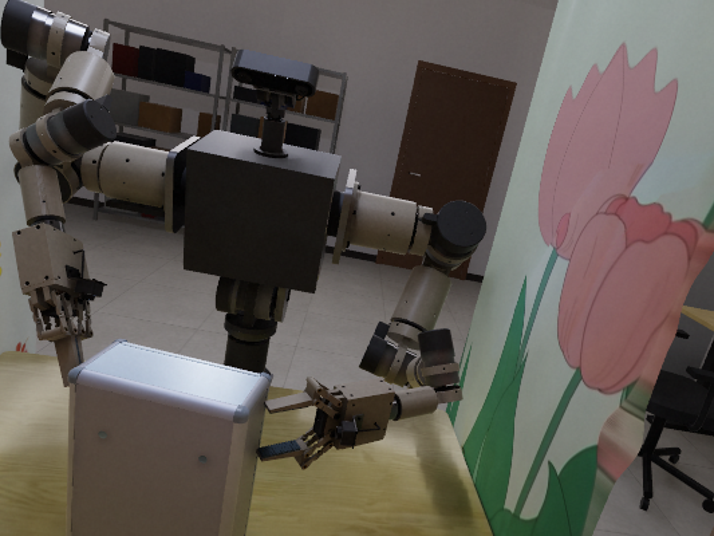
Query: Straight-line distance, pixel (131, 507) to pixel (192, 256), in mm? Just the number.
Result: 549
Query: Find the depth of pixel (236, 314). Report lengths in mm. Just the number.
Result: 1227
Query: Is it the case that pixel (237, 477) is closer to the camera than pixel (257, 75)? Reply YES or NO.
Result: YES.
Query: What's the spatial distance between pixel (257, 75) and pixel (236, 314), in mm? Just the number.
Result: 570
